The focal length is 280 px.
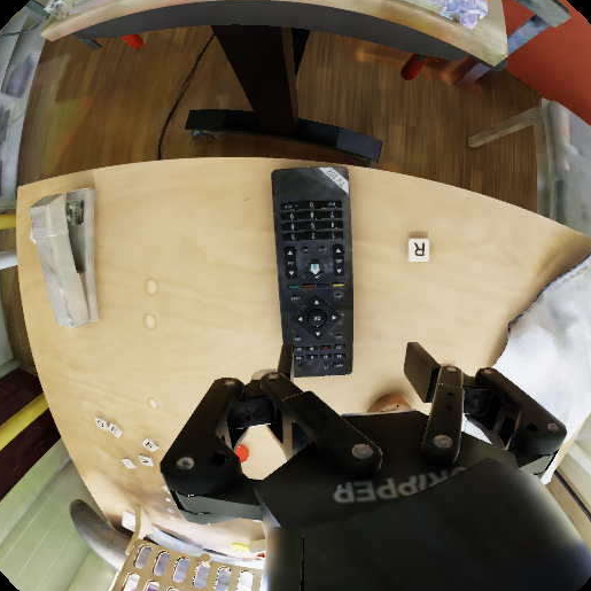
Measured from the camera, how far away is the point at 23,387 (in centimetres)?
101.0

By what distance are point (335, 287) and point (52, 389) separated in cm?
41.4

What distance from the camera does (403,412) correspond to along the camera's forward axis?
3.64 inches

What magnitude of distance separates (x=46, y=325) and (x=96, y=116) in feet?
3.857

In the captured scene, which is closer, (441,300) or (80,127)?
(441,300)

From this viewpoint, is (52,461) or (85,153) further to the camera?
(85,153)

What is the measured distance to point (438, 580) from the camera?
1.9 cm

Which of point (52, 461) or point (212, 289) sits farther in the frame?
point (52, 461)

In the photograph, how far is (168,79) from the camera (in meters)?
0.802

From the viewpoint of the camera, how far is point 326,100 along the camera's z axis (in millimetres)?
817

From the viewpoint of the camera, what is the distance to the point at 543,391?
0.663 ft

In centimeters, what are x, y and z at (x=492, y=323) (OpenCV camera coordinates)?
(19.4, 2.6, 22.4)

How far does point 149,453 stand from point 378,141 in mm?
901

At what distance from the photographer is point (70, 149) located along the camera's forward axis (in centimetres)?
87.2

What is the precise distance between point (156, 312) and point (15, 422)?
3.323ft

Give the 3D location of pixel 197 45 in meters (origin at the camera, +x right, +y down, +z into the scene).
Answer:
(-0.401, -1.026, 0.759)

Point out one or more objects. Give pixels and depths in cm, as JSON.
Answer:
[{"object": "chair", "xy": [569, 191], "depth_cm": 39.8}, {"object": "long grey box", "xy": [74, 296], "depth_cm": 20.4}, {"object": "barrier post", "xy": [9, 223], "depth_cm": 72.9}, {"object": "black remote control", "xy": [302, 220], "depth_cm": 18.7}]

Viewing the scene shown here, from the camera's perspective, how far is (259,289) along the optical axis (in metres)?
0.227
